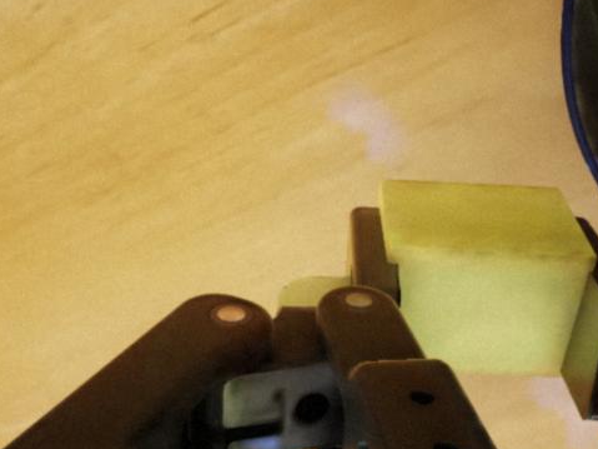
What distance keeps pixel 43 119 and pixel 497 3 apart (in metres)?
0.138

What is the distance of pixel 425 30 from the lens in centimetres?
24.6

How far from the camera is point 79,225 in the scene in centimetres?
29.0

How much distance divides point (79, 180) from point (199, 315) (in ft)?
0.565

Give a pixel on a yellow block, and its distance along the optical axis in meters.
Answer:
(513, 274), 0.145 meters

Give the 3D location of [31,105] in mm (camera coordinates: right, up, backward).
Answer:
(-81, 36, -263)

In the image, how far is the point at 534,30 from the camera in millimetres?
245

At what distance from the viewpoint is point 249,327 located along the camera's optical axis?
11.7 cm

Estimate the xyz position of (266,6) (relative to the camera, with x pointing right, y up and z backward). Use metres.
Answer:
(-0.009, 0.060, -0.242)

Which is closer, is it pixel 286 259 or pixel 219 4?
pixel 219 4

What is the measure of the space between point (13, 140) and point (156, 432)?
19.3 cm

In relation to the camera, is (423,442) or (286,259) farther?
(286,259)

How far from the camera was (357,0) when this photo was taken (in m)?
0.241

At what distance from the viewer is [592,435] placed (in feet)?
1.146

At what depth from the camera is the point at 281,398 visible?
121 mm

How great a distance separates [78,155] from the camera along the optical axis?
273 millimetres

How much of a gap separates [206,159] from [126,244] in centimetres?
4.6
